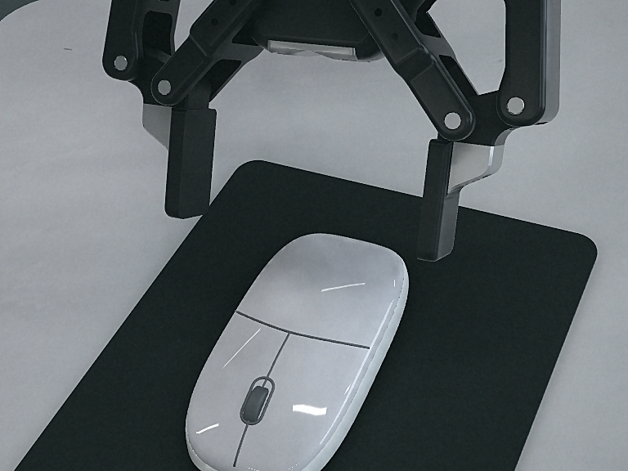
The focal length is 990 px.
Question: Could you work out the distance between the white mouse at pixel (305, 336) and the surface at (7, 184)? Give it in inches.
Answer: about 7.7 in

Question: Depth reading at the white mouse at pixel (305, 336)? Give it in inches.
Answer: about 13.9 in

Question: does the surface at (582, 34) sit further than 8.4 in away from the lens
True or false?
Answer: true

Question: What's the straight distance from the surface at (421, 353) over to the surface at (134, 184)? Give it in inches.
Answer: about 6.6 in

